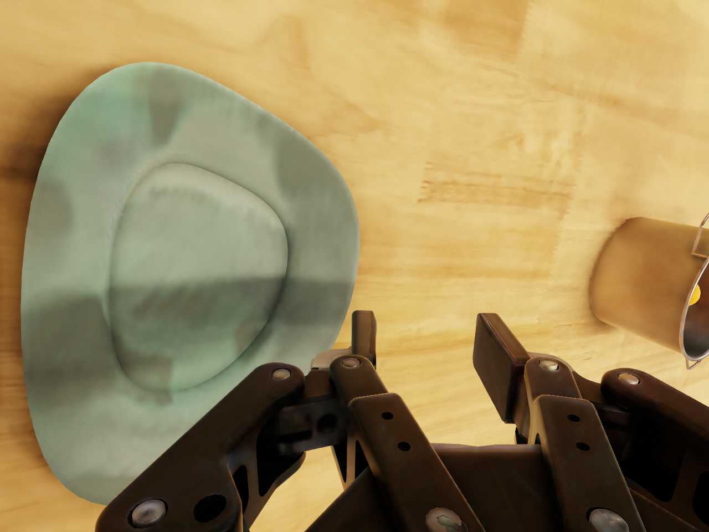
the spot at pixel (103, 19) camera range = 15.4 cm
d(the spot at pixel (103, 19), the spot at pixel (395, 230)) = 15.3 cm
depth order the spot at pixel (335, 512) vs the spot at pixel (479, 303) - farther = the spot at pixel (479, 303)
